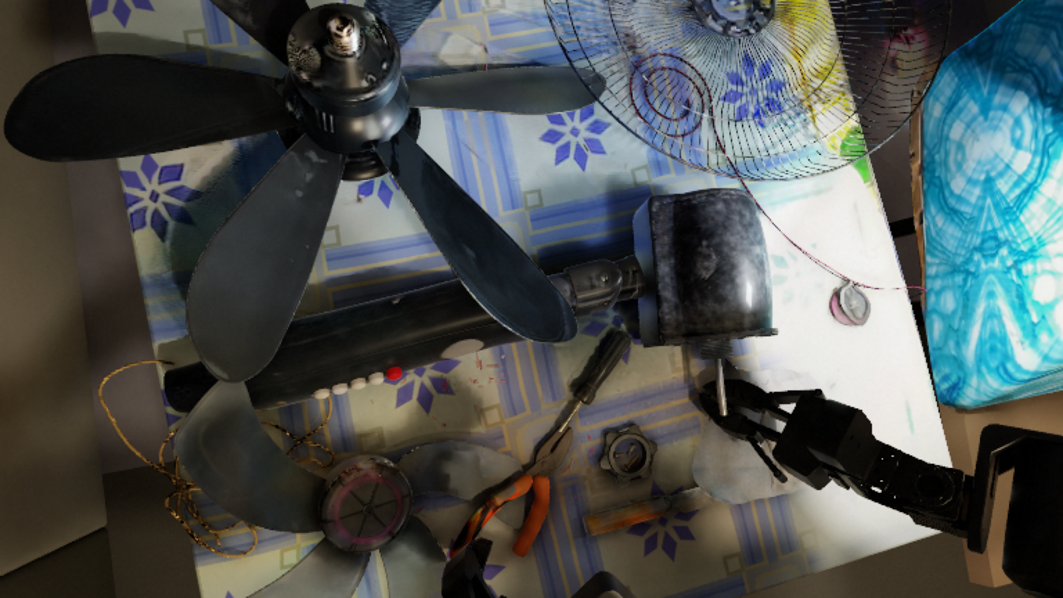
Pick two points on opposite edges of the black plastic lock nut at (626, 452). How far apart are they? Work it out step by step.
Real span ≈ 7.4 cm
Edge pixels: (605, 431), (650, 476)
Span in pixels = √((650 - 605)² + (476 - 431)²) = 64 px
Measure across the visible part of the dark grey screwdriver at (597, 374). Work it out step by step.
Real span ≈ 13.4 cm
Edge pixels: (560, 431), (625, 333)
Span in pixels = √((625 - 560)² + (431 - 333)²) = 118 px
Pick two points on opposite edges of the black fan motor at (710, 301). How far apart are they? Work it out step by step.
Real span ≈ 14.0 cm
Edge pixels: (639, 311), (772, 294)
Span in pixels = √((772 - 639)² + (311 - 294)²) = 134 px
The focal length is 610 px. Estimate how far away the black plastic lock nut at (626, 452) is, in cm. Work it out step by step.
Depth = focal length × real span / span in pixels = 610 × 7.4 / 64 = 70.5 cm
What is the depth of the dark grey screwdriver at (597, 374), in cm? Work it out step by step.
Depth = focal length × real span / span in pixels = 610 × 13.4 / 118 = 69.3 cm
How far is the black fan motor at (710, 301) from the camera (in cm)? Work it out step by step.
Depth = focal length × real span / span in pixels = 610 × 14.0 / 134 = 63.7 cm
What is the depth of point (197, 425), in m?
0.557
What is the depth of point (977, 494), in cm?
50.9
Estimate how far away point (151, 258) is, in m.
0.660
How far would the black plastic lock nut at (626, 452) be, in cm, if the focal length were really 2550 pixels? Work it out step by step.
Depth = focal length × real span / span in pixels = 2550 × 7.4 / 64 = 294.8 cm
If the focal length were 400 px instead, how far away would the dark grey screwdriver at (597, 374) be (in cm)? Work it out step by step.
Depth = focal length × real span / span in pixels = 400 × 13.4 / 118 = 45.4 cm
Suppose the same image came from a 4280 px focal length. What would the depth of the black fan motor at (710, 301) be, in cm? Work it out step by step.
Depth = focal length × real span / span in pixels = 4280 × 14.0 / 134 = 447.2 cm
